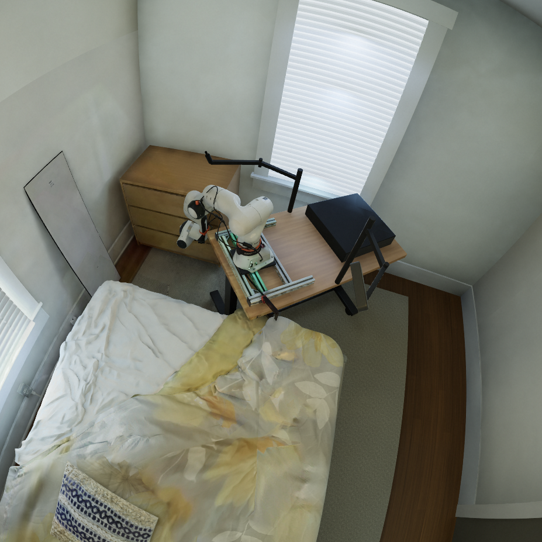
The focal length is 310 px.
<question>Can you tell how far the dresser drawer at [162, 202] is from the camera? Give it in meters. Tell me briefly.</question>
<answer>Its depth is about 2.13 meters.</answer>
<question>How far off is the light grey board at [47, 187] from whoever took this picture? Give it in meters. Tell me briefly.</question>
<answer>I'd estimate 1.40 meters.</answer>
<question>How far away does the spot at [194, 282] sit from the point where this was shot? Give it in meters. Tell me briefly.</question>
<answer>The depth is 2.54 meters.</answer>
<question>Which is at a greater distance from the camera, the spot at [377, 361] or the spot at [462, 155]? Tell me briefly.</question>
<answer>Looks like the spot at [377, 361].</answer>
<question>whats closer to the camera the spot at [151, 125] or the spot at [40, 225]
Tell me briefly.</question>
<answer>The spot at [40, 225], by the look of it.</answer>
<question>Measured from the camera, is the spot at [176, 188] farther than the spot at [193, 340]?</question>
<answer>yes</answer>
